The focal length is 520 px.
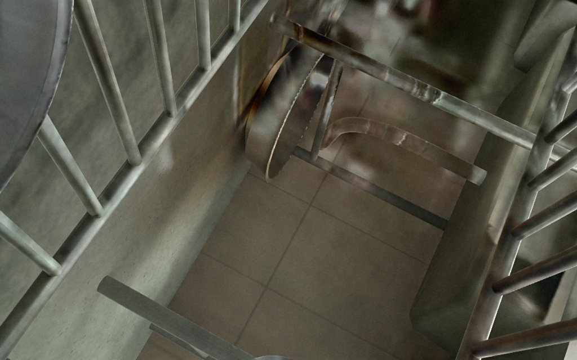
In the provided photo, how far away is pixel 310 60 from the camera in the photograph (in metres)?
1.314

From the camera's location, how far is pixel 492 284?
0.615 meters

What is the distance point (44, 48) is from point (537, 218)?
20.82 inches

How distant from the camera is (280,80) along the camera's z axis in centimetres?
129.5

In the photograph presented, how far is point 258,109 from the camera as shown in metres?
1.309

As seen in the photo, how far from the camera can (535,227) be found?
599 mm

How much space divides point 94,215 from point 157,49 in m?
0.199

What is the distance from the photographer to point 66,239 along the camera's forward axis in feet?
1.887

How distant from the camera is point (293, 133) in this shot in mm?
1669

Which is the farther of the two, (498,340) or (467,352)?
(467,352)

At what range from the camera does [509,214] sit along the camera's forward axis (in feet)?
2.173

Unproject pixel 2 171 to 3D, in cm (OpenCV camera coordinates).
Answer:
(-17.7, -0.5, 31.9)

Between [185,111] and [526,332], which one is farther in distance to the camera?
[185,111]

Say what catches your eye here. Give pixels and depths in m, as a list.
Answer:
- basin [289, 120]: 1.669 m
- steel drying rack [71, 256]: 0.568 m

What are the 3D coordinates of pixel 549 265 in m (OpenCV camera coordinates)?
(0.257, 0.085, 0.507)

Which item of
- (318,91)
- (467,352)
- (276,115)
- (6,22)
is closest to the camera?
(6,22)

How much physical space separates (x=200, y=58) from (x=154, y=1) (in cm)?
19.3

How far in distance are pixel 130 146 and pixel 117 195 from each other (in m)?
0.067
